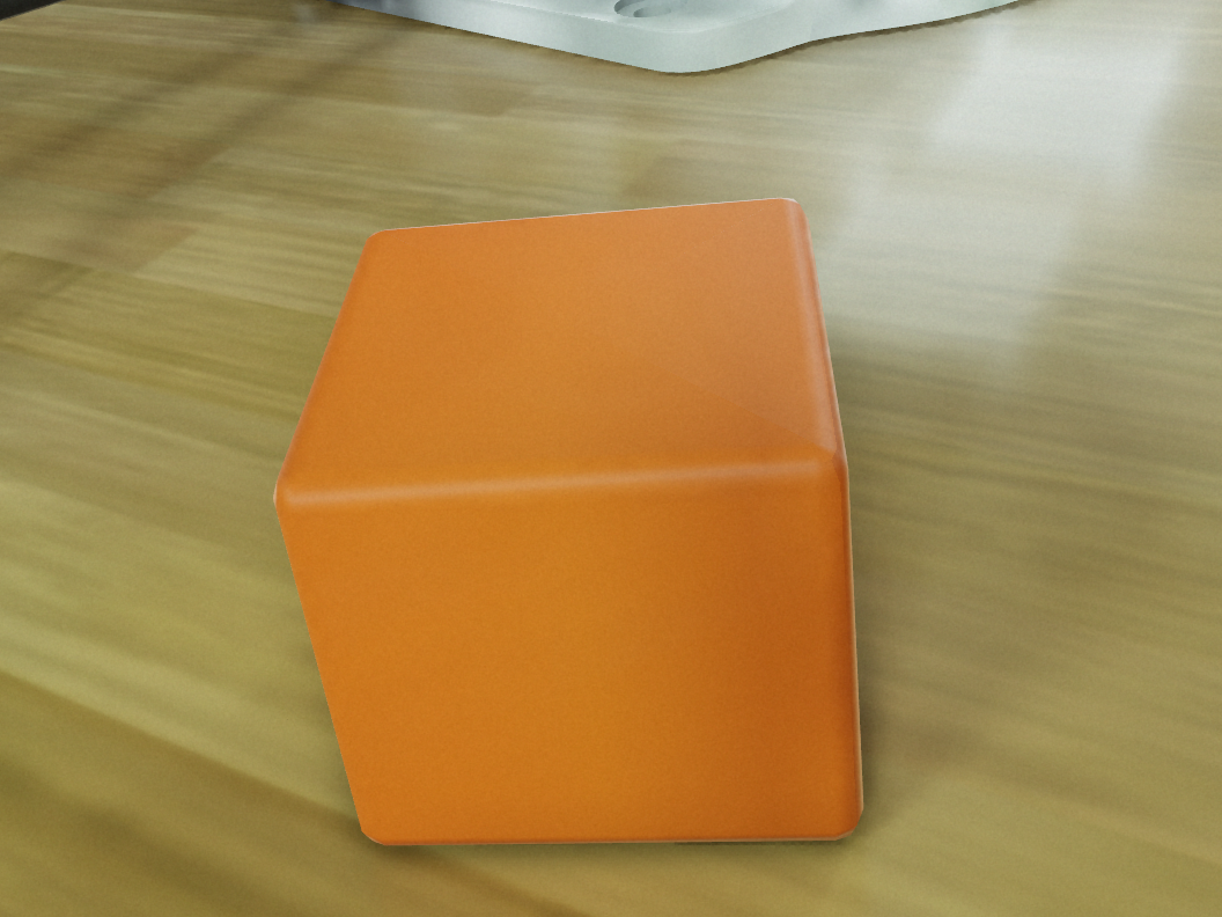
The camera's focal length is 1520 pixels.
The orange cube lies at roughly 138 mm from the camera.
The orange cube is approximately 51 mm in width.
